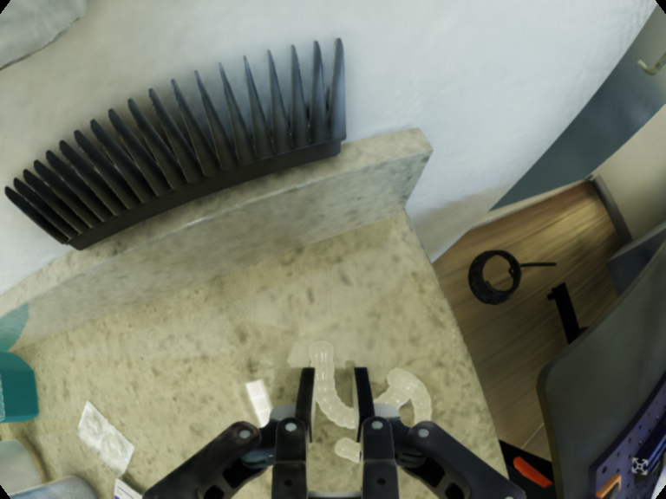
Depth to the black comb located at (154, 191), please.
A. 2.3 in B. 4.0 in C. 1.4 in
B
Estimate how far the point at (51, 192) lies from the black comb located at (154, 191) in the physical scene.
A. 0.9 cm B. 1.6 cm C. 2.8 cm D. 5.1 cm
D
